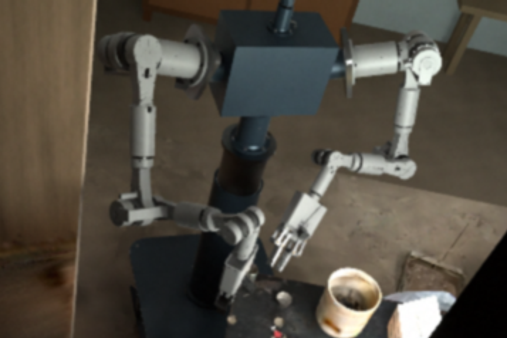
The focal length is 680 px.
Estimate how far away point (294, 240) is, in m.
1.847
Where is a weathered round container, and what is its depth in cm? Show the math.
Position in the image: (361, 293)
Edges: (331, 336), (363, 272)
Apparent size = sqrt((363 - 331)**2 + (336 - 272)**2) = 72 px
Actual size ~ 19.0 cm
Depth = focal length * actual size / apparent size = 680 * 19.0 / 72 = 179.4 cm
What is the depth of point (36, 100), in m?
1.411
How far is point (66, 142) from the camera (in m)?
1.491
